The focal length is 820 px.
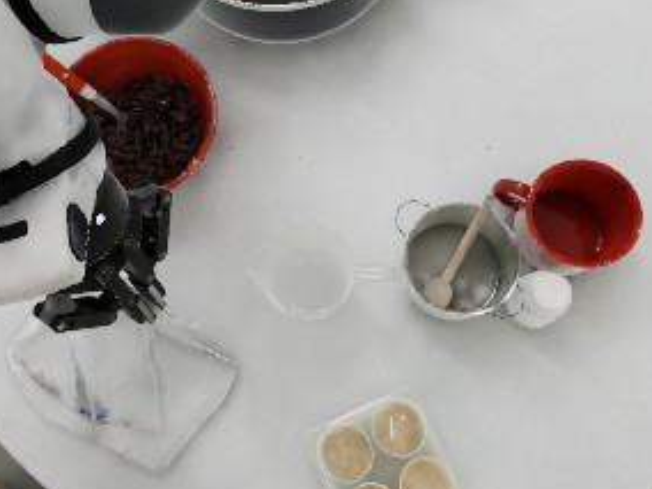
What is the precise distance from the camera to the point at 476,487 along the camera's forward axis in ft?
2.407

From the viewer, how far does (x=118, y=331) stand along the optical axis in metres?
0.750

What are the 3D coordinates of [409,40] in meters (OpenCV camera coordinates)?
(0.081, -0.204, 0.808)

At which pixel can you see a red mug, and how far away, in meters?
(593, 223), 0.771 meters

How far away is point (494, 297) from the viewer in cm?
75.9

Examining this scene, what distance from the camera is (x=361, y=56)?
80.5 centimetres

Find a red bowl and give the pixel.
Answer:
(106,67)

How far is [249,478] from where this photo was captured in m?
0.735

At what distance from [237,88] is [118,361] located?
0.285m

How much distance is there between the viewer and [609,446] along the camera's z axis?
0.739 meters

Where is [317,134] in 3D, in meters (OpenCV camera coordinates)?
(-0.010, -0.108, 0.791)

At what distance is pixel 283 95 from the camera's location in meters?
0.798

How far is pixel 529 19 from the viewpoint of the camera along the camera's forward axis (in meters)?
0.810

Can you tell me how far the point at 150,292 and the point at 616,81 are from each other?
0.485m

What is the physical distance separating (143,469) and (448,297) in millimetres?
308

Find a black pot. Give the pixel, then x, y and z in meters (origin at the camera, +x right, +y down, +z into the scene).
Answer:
(297, 19), at (-0.027, -0.204, 0.725)
